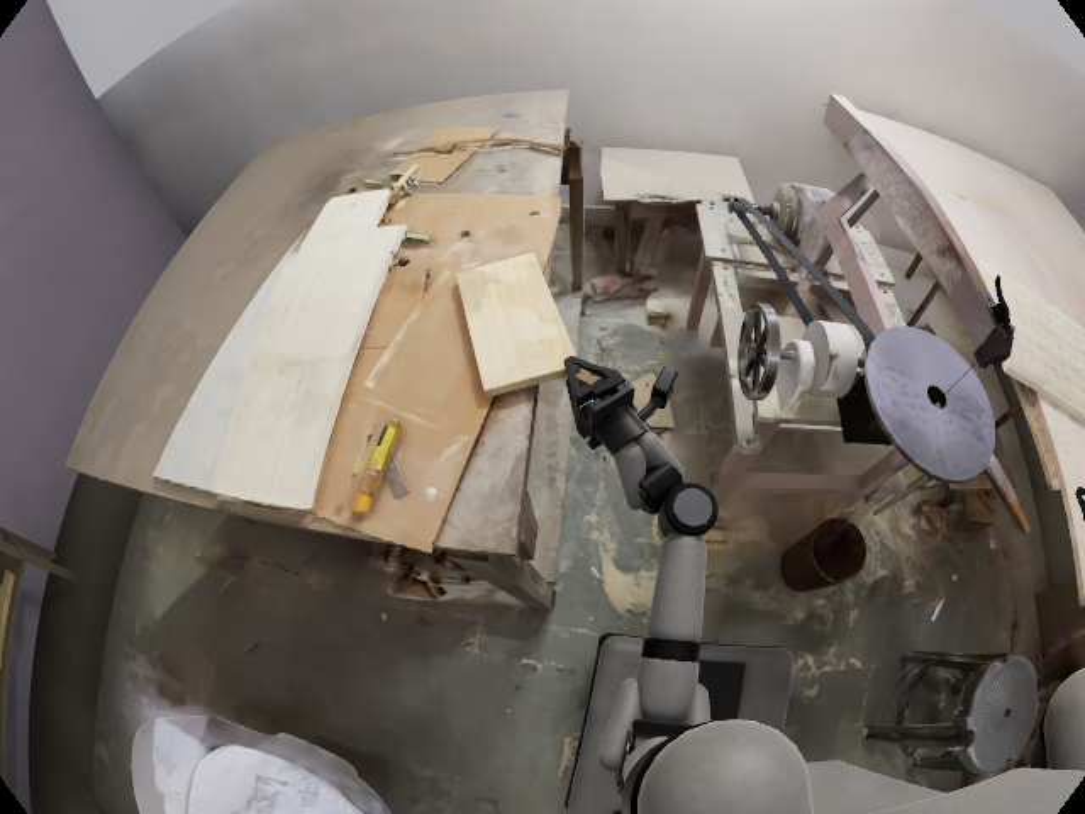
In the real world, how wide is the small wooden board at column 509, row 333? roughly 5.4 inches
From where the camera stands, is the hardboard offcut at column 436, row 167 or the small wooden board at column 509, row 333 closer? The small wooden board is in front.
